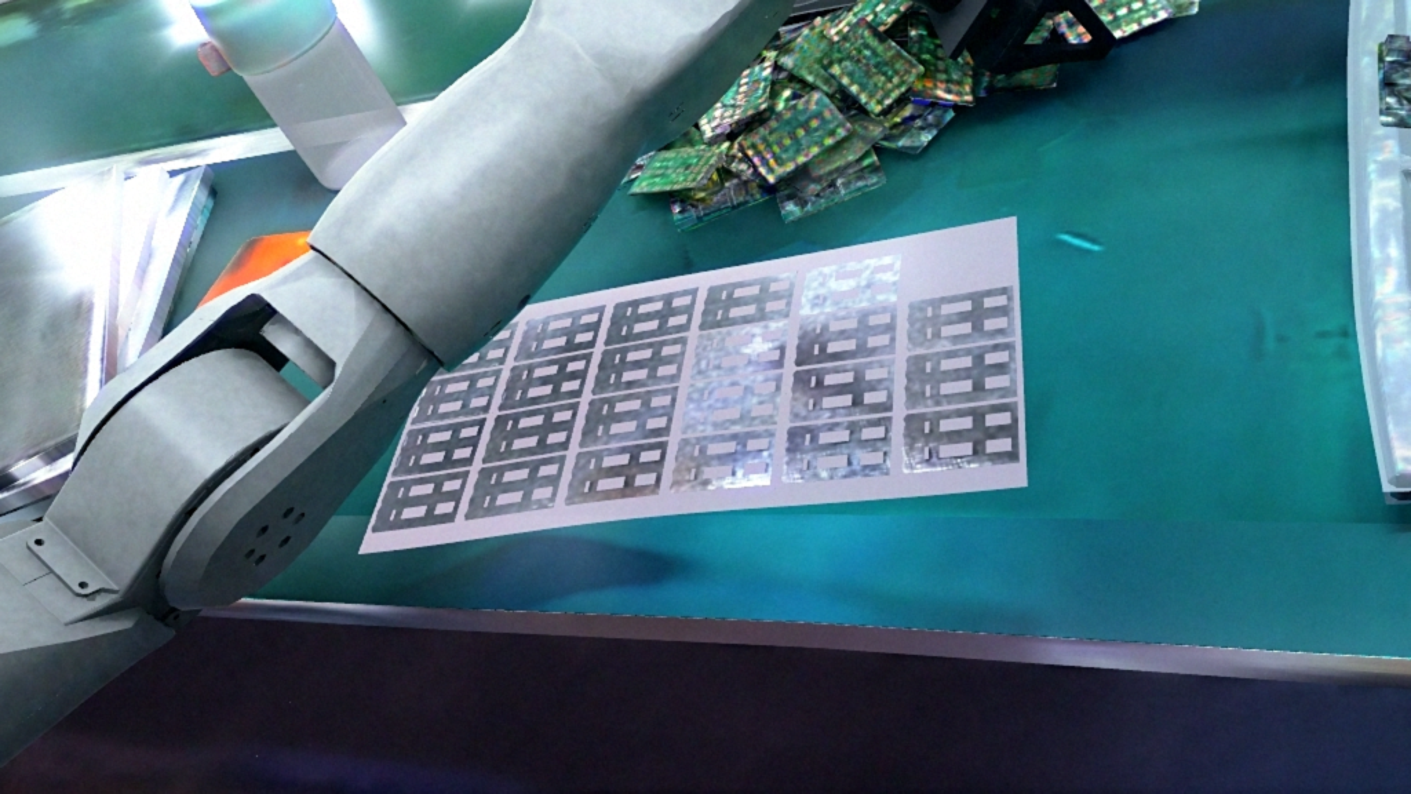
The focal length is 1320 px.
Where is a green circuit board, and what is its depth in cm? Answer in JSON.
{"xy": [877, 86], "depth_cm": 80.9}
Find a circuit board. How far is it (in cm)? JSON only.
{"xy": [772, 146], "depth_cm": 82.3}
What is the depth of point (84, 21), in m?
1.607
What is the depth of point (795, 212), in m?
0.801
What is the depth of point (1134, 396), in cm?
61.3
